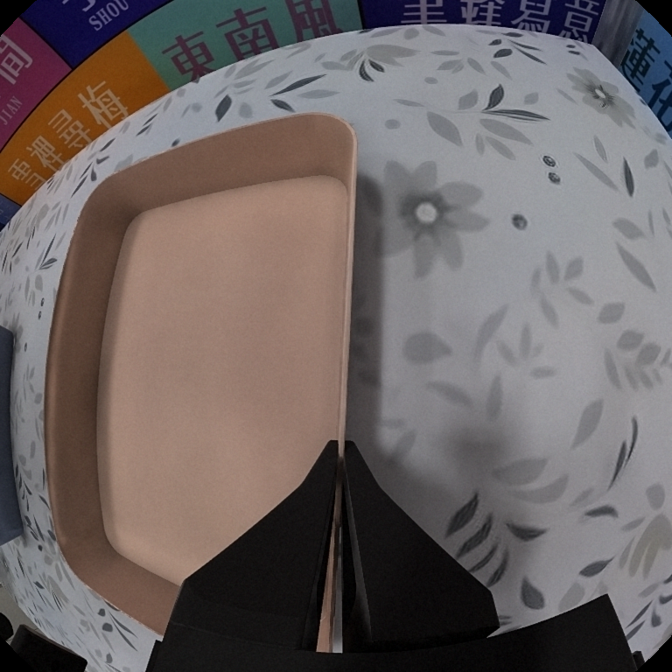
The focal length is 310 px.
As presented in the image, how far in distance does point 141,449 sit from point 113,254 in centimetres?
13.5

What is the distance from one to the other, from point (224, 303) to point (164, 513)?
0.127 meters

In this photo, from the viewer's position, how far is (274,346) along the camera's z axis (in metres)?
0.143

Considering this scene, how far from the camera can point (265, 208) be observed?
158 mm

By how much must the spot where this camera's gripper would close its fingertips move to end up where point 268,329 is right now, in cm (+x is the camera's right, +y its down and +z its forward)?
(-3.4, -4.5, 3.9)

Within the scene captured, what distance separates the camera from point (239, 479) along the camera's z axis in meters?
0.135

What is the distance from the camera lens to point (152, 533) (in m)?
0.139

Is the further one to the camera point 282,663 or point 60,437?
point 60,437

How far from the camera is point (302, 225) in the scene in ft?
0.496

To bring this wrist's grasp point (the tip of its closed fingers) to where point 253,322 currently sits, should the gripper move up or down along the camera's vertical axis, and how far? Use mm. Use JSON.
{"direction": "up", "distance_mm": 48}

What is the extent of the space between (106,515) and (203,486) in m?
0.104

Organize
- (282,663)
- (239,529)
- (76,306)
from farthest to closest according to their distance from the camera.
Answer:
1. (76,306)
2. (239,529)
3. (282,663)

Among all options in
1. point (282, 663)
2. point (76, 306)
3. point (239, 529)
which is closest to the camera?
point (282, 663)

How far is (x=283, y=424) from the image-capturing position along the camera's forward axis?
0.135 m

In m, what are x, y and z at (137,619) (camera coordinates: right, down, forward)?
(-0.109, 0.156, 0.093)

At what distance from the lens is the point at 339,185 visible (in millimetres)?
151

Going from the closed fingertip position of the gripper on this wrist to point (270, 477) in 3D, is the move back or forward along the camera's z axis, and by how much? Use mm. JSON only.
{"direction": "forward", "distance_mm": 26}

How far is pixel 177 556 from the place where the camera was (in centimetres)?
13.4

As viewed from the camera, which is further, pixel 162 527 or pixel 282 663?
pixel 162 527

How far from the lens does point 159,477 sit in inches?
5.67

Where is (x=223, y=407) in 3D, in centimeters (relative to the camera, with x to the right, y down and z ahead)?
(-5.5, 3.5, 14.3)

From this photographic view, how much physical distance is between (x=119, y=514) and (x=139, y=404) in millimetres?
83

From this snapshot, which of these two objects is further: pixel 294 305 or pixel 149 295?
pixel 149 295

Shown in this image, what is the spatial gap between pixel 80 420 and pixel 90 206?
144 millimetres

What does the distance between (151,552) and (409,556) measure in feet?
0.617

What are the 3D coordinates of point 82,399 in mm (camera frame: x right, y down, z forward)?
(-166, 42, 153)

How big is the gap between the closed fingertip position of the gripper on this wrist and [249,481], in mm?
58
